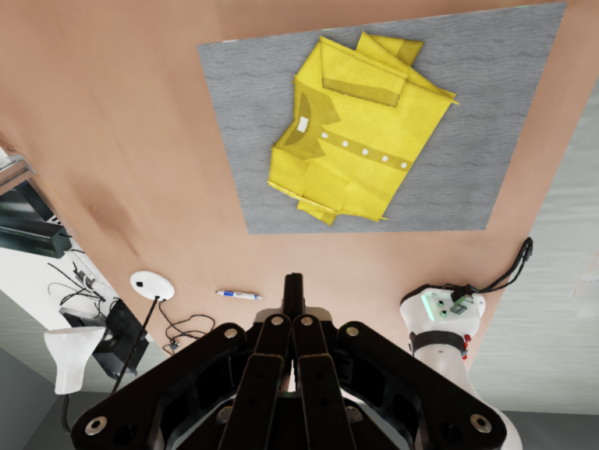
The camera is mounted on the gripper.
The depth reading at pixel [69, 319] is 42 inches.
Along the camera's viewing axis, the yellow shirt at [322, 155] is 20 inches out.
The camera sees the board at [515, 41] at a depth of 15 inches.
